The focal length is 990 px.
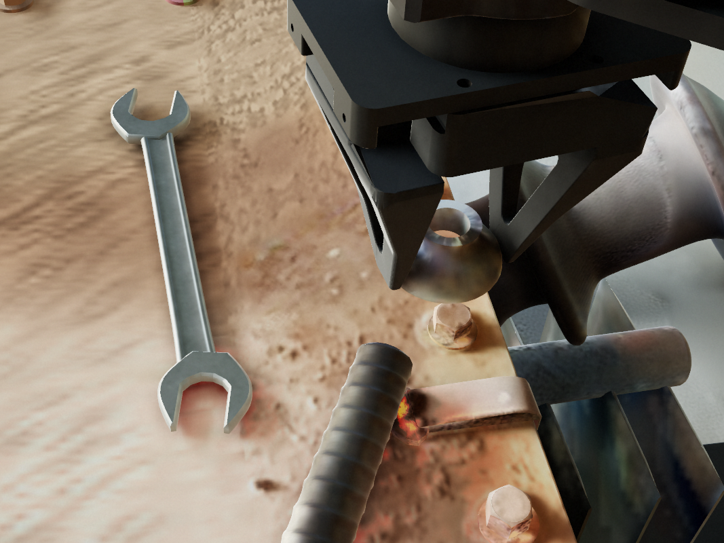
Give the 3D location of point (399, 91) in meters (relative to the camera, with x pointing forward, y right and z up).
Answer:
(0.256, 0.010, 0.046)

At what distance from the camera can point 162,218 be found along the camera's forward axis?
45.1 centimetres

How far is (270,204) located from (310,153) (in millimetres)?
44

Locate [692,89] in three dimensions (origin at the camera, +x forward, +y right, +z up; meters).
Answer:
(0.532, 0.177, 0.098)

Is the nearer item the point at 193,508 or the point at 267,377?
the point at 193,508

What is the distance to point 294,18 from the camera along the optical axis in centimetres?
28.7

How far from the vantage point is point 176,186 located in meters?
0.465

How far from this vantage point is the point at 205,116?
1.697ft

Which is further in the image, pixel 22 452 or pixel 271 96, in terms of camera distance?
pixel 271 96

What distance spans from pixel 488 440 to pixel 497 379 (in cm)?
2.6

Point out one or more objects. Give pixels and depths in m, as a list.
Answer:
- silver open end wrench (190, 359): 0.395 m
- sledgehammer (357, 465): 0.345 m

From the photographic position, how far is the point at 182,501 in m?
0.360

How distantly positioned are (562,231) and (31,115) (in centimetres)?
29.0

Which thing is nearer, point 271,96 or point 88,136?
point 88,136

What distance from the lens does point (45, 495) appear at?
1.177ft

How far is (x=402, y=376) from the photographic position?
0.381 meters

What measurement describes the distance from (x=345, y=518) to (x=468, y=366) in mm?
106

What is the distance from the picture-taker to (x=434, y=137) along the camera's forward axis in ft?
0.882
